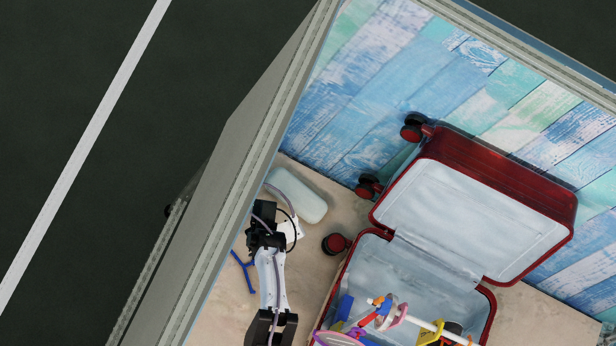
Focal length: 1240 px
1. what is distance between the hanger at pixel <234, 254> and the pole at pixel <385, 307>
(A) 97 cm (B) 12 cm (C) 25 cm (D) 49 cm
(D) 49 cm
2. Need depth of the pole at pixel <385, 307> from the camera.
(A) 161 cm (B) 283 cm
(B) 283 cm
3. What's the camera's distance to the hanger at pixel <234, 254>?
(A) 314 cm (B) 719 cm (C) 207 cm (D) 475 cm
(A) 314 cm
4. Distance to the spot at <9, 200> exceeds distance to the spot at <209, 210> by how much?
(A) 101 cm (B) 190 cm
(A) 101 cm
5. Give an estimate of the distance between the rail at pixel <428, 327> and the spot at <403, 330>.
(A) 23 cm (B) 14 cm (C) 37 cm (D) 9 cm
(C) 37 cm
